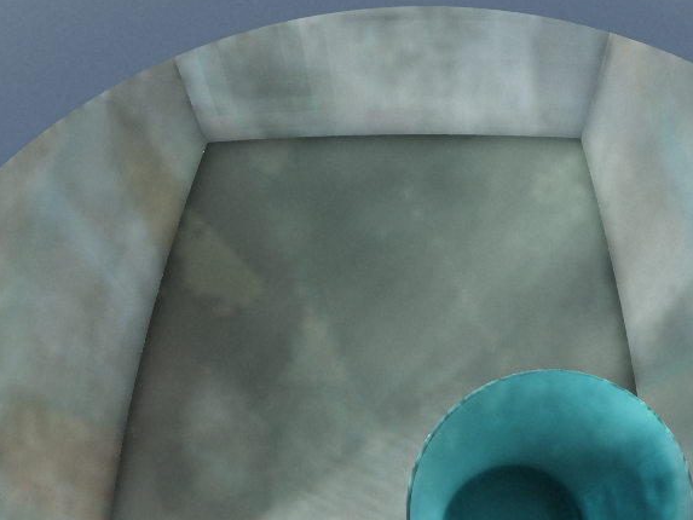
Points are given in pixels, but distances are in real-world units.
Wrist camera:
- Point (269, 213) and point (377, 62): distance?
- About 10.1 centimeters
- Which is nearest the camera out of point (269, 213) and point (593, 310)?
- Point (593, 310)
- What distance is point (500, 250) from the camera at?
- About 26.1 centimeters
